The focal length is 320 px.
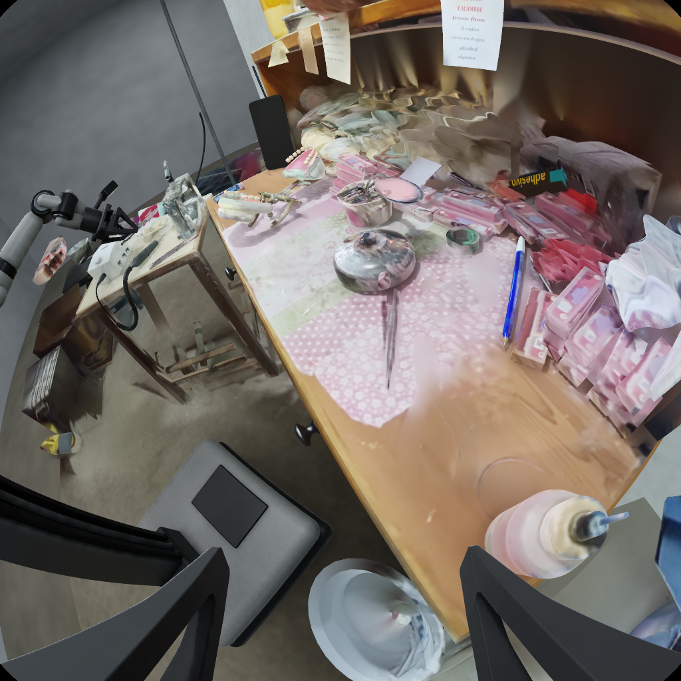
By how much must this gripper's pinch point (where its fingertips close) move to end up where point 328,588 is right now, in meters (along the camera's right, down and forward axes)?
(-0.025, 0.429, 0.437)

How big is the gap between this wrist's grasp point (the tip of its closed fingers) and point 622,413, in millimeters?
231

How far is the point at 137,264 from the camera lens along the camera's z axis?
0.78 meters

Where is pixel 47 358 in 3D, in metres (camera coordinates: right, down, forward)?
(-1.517, 0.095, 1.189)

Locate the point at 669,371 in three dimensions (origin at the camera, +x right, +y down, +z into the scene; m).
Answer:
(0.213, 0.020, 0.131)

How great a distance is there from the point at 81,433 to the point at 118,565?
4.121 ft

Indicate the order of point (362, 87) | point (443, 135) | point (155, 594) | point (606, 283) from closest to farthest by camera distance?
point (155, 594), point (606, 283), point (443, 135), point (362, 87)

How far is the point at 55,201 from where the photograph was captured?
44.3 cm

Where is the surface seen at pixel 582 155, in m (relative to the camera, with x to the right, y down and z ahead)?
(0.257, -0.196, 0.236)

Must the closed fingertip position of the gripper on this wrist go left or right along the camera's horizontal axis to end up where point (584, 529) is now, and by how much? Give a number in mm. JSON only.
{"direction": "right", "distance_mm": 84}

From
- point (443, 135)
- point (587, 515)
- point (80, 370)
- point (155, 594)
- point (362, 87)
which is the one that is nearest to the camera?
point (155, 594)

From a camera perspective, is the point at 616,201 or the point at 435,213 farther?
the point at 435,213

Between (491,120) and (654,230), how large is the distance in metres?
0.30

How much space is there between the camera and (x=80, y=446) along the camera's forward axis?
1.23m

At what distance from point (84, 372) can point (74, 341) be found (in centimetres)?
21.4

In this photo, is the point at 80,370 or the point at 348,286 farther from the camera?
the point at 80,370

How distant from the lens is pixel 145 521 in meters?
0.75

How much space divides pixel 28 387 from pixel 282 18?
1869 mm

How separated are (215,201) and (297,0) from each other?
0.42 metres

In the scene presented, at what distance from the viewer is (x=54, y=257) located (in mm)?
1137

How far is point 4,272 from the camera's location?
38.5 centimetres

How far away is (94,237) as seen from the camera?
57.9cm

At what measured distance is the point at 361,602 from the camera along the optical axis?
0.58 meters

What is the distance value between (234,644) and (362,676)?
0.44 m

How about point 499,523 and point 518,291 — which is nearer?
point 499,523

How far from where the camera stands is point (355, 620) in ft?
1.80

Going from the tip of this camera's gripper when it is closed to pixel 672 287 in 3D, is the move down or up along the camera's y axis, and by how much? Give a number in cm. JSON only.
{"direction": "up", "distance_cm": 11.1}
